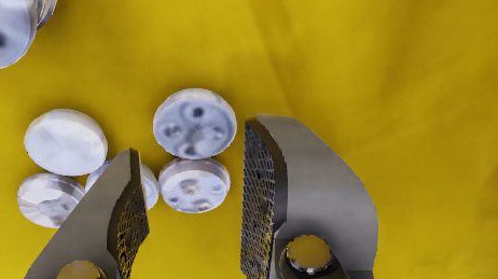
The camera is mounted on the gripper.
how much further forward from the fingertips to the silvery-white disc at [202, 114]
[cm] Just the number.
0.9
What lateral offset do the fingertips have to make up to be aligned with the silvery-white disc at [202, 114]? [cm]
right: 0.3
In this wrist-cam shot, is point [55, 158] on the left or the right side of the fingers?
left
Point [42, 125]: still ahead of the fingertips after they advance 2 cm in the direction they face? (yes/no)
no
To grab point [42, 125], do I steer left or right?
left
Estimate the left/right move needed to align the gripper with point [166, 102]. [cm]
left: 0.8
